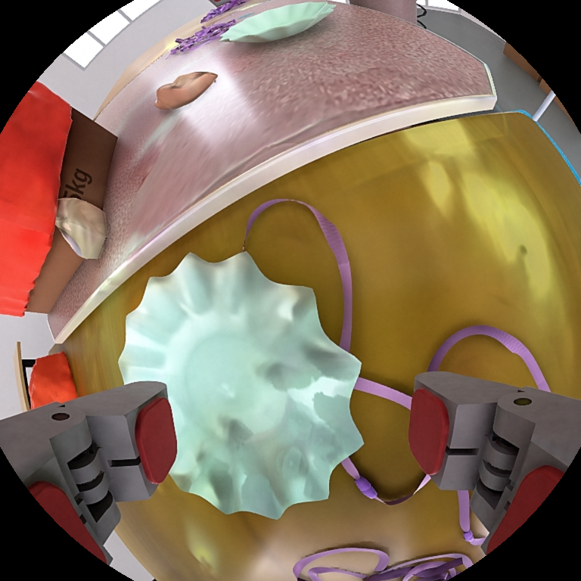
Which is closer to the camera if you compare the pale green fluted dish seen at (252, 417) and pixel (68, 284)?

The pale green fluted dish seen at (252, 417).

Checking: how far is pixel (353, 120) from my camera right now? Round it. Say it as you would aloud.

Five inches.

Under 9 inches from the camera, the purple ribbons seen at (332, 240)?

Yes.

